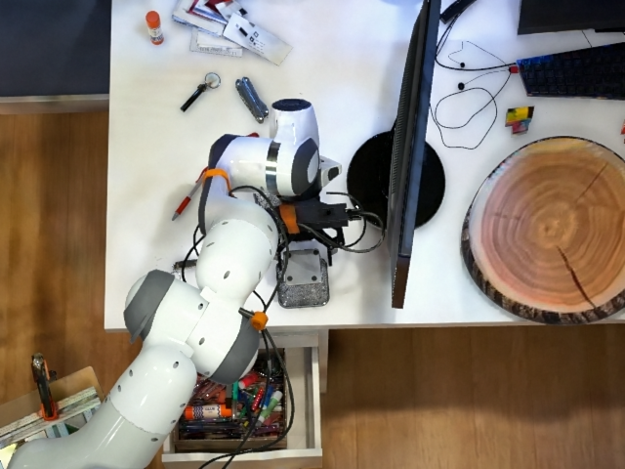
Please identify which of the black keyboard at column 582, row 72 and the black monitor at column 414, row 171 is nearest the camera.
the black monitor
Please identify which of the spot at pixel column 95, row 432 and the spot at pixel column 280, row 371 is nearest the camera.
the spot at pixel column 95, row 432
Please identify which of the spot at pixel column 503, row 437 and the wood slice at column 532, row 254 is nearest the camera.
the wood slice at column 532, row 254
